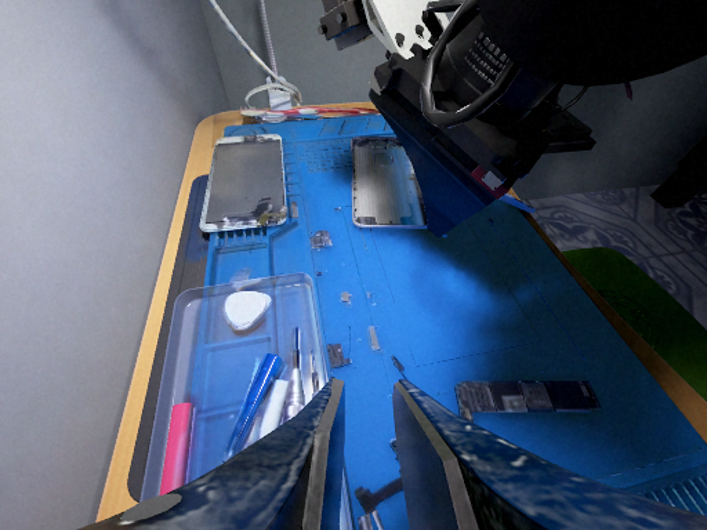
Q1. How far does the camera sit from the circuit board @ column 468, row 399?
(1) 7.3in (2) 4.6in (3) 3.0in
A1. (1)

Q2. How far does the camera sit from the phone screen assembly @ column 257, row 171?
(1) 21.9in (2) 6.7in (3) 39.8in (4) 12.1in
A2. (4)

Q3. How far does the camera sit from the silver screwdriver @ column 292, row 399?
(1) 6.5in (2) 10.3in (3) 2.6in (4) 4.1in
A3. (1)

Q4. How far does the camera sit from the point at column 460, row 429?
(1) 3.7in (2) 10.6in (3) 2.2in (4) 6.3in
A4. (3)

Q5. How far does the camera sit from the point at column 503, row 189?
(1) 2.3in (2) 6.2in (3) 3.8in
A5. (2)

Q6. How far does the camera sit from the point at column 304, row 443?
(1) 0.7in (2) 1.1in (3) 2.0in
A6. (3)

